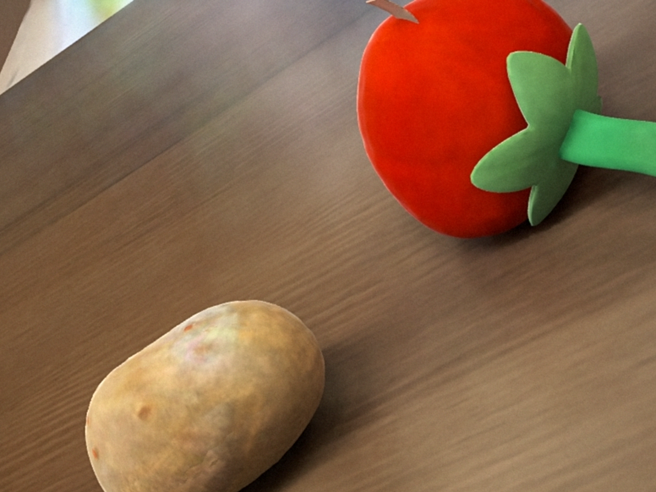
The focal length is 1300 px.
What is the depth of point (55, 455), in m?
0.35
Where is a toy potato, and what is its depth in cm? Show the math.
Pixel: (152, 418)
Endpoints: (99, 481), (315, 336)
Size in pixels = sqrt((315 - 99)**2 + (481 - 336)**2) = 260 px
True size ~ 5.5 cm
Depth = focal length * true size / size in pixels = 1300 * 5.5 / 260 = 27.5 cm
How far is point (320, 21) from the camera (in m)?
0.43
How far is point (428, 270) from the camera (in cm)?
29.6
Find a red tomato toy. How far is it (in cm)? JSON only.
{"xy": [487, 111], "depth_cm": 25.8}
